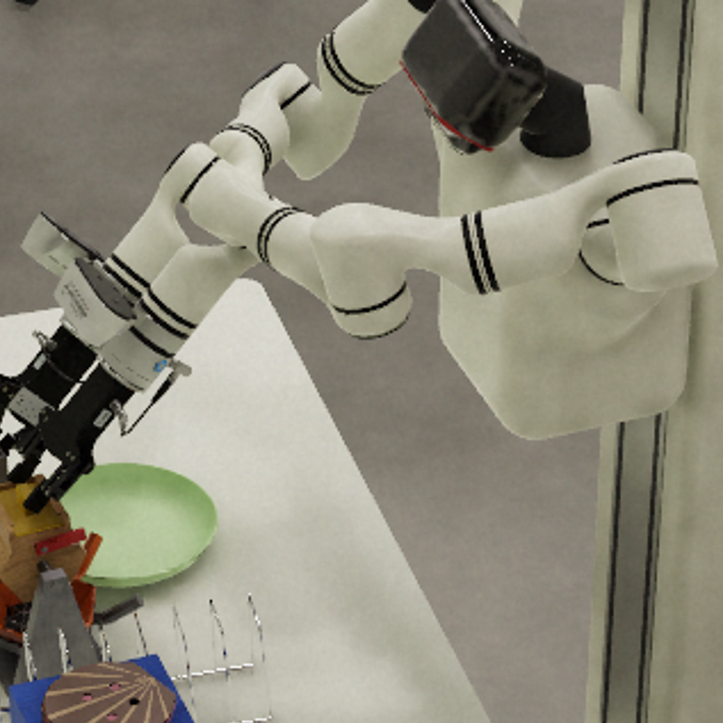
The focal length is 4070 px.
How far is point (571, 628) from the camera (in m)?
5.081
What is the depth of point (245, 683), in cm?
382.1
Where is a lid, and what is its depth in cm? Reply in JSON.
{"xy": [10, 502], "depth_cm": 379.0}
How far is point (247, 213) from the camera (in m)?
3.619
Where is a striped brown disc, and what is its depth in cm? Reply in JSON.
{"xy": [69, 721], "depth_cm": 357.3}
